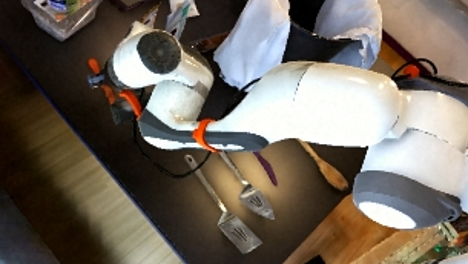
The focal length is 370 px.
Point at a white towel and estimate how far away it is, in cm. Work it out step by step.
Pixel: (252, 48)
Edge pixels: (244, 7), (288, 33)
Size in pixels = √((288 - 244)² + (33 - 7)²) = 51 px
Real size ≈ 11.8 cm
Depth = focal length × real size / size in pixels = 370 × 11.8 / 51 = 85.6 cm
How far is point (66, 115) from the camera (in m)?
0.887
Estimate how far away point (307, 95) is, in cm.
47.2
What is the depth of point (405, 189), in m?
0.436
